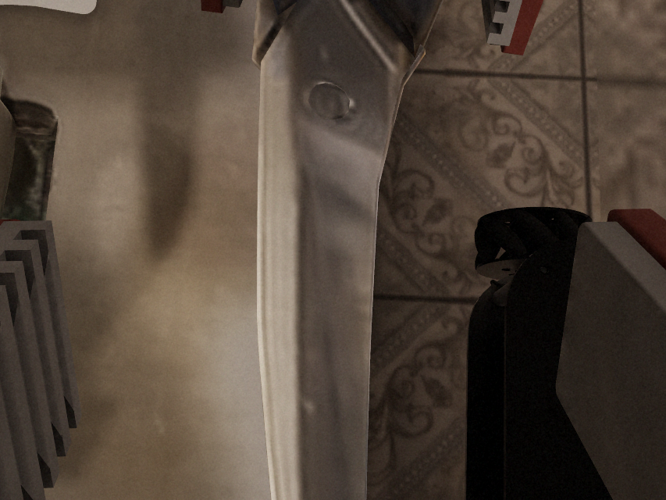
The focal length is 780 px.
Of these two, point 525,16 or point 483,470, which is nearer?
point 525,16

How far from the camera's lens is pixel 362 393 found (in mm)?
127

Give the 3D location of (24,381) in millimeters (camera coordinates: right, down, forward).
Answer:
(-24, 10, 60)

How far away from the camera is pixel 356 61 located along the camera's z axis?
142mm

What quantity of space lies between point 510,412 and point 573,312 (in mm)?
700

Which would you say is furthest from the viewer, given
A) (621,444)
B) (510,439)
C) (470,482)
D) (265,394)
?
(470,482)

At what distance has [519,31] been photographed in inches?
5.44

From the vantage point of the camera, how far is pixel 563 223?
3.097 feet

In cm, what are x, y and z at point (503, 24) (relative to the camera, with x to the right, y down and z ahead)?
(3.0, -3.9, 13.8)

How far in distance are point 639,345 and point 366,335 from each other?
0.07 meters

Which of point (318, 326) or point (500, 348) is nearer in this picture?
point (318, 326)

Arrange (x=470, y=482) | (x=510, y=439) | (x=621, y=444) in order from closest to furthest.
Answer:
(x=621, y=444), (x=510, y=439), (x=470, y=482)

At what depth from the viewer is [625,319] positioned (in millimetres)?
60

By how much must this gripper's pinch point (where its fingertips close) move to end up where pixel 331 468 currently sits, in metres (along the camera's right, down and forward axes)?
(0.001, 0.029, 0.052)

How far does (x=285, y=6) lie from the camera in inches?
5.71

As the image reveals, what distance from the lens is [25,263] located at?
0.199 feet

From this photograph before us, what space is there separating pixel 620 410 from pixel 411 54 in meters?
0.10

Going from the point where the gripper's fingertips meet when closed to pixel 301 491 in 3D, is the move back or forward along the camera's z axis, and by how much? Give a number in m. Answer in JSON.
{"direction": "forward", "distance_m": 0.051}

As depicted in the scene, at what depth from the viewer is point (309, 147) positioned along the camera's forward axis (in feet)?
0.45

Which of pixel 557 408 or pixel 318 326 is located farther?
pixel 557 408

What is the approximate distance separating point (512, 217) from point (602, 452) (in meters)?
0.95

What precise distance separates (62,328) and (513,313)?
28.46 inches

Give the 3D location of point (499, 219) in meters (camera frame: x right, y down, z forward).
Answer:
(0.211, -0.038, 1.000)

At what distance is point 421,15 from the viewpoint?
140mm

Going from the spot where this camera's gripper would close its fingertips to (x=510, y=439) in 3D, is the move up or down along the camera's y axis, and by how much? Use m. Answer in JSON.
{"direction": "down", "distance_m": 0.171}

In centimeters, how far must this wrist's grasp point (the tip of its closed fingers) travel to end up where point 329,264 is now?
6.1
